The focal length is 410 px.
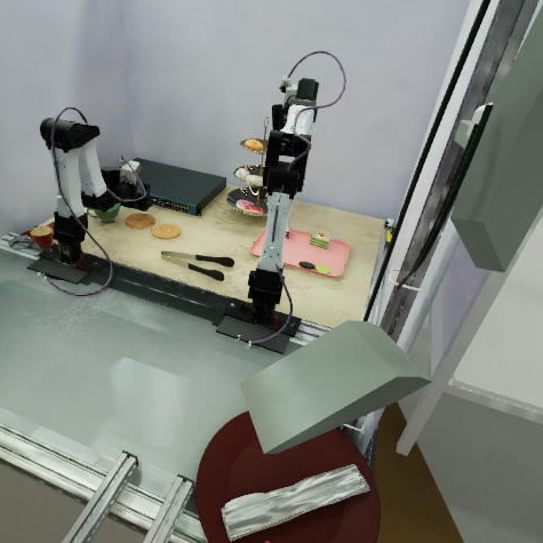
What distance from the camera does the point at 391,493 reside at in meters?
1.108

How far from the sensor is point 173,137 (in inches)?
69.40

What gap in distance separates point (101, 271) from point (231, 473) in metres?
0.716

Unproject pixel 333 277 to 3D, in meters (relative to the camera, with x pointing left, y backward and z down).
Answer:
(-0.186, -1.280, 0.017)

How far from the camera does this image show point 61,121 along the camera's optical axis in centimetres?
100.5

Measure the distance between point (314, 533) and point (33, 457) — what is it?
1.688 feet

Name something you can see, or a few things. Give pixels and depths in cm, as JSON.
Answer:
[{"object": "dark red plate", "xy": [233, 456], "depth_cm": 76.9}, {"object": "pink tray", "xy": [293, 252], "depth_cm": 138.0}]

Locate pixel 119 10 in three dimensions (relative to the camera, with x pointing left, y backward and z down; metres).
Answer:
(0.583, -1.516, -0.998)

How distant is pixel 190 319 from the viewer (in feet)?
3.476

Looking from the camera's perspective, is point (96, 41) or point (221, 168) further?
point (221, 168)

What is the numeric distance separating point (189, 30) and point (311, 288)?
107.9 centimetres

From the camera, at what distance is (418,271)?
1.941ft

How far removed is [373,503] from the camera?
727mm

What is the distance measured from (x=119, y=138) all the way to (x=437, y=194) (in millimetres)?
1553

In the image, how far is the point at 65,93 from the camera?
1367 millimetres

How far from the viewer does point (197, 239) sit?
1385 mm

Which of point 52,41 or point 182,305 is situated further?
point 52,41
